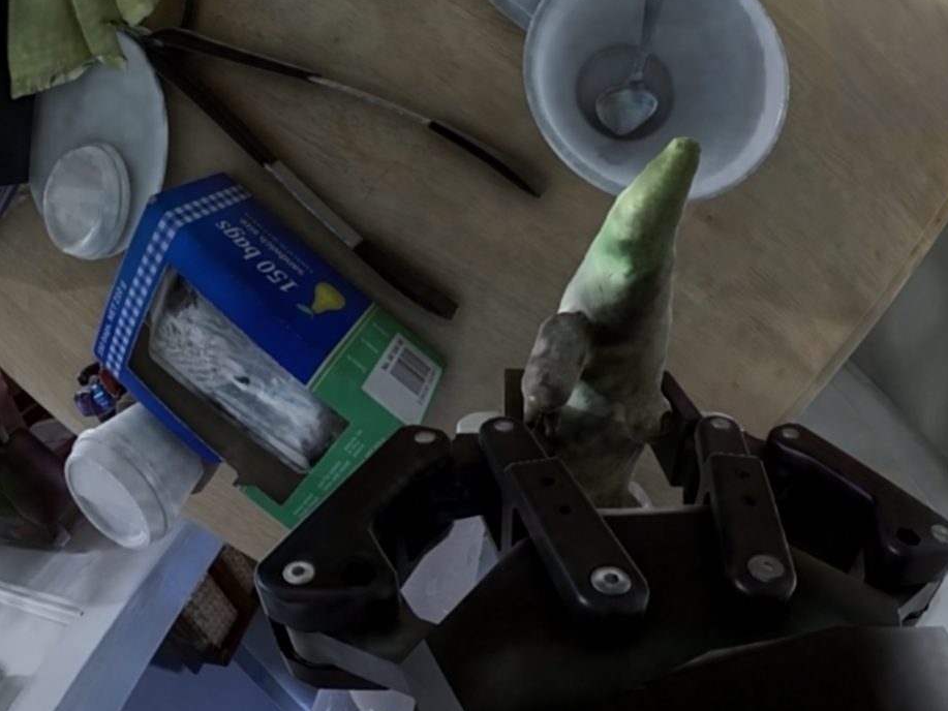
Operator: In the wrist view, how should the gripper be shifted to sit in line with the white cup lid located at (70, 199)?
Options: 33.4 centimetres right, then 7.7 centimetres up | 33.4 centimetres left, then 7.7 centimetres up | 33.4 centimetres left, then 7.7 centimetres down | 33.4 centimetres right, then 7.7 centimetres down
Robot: 33.4 centimetres left, then 7.7 centimetres up
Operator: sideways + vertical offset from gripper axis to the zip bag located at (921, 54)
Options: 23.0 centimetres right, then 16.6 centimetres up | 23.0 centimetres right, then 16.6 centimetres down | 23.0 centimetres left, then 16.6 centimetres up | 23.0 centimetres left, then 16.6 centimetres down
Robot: 23.0 centimetres right, then 16.6 centimetres up
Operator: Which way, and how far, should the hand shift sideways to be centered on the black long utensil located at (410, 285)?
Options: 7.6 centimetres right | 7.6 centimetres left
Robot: 7.6 centimetres left
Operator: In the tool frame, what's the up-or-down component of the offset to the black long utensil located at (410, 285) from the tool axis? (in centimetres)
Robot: 0.3 centimetres up
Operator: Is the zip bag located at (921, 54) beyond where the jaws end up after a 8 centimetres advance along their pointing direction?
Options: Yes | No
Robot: Yes
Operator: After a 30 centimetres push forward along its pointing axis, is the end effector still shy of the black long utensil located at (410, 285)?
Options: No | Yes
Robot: No
